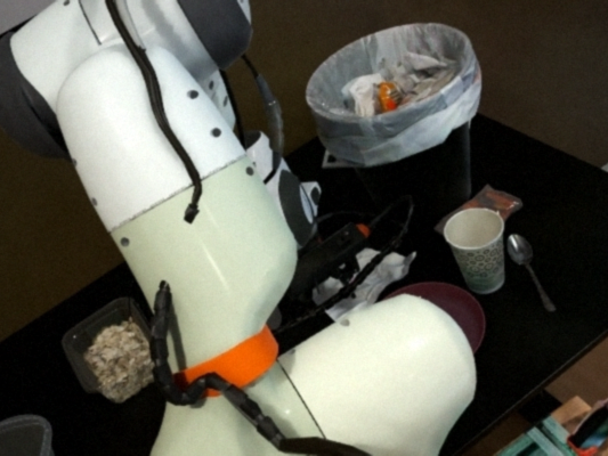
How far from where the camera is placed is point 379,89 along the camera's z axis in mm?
1255

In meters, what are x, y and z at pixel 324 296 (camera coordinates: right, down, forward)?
(0.034, 0.116, 1.215)

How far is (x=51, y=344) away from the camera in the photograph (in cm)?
138.3

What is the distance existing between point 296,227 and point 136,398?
1.658 ft

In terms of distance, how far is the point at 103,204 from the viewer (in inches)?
18.57

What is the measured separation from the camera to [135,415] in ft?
3.87

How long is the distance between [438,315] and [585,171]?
2.780 ft

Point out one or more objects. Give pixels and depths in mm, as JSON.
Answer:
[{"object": "clear plastic box", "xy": [121, 390], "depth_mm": 1192}, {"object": "white paper cup", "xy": [485, 238], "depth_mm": 1131}, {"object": "silver spoon", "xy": [520, 257], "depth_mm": 1154}]

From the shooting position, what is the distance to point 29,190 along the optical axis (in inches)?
52.99

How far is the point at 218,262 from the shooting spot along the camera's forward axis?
0.46 meters

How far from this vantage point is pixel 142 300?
4.566ft

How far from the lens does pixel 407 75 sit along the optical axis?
4.016 feet

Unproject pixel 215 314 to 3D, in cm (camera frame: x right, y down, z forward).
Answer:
(-5.7, 5.5, 46.2)

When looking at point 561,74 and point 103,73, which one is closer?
point 103,73

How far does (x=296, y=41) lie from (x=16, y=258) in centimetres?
70.0

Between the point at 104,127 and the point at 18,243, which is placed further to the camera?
the point at 18,243

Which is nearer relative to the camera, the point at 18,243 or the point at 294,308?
the point at 294,308

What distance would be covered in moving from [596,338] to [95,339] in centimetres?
83.5
